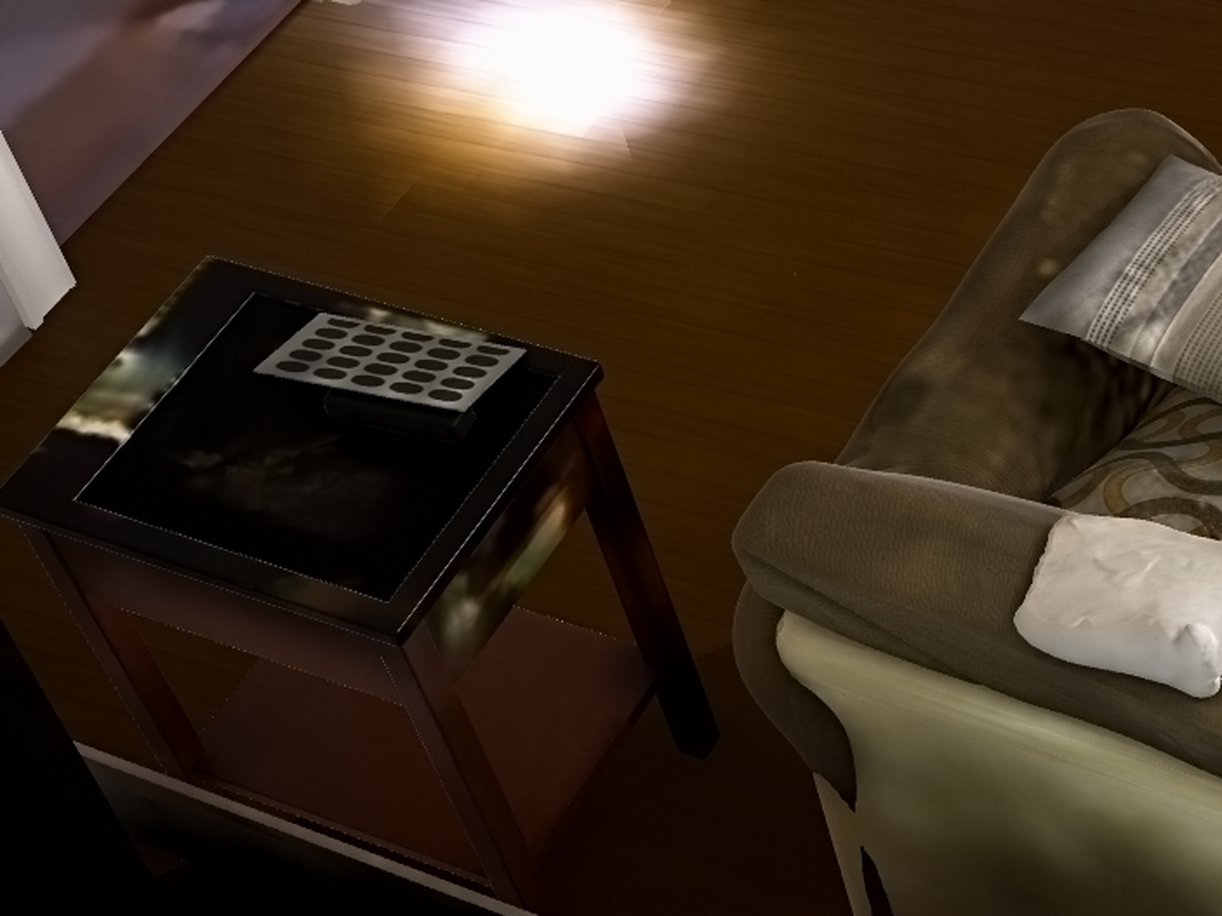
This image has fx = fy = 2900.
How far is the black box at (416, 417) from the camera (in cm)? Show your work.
True size: about 17.5 cm
Endpoints: (323, 405), (471, 425)
Size in the image = sqrt((471 - 323)^2 + (425 - 405)^2) = 149 px
Distance from the camera = focal length * true size / size in the image = 2900 * 17.5 / 149 = 340.6 cm
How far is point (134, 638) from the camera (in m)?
3.450
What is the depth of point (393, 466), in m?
3.198
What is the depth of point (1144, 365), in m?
2.971
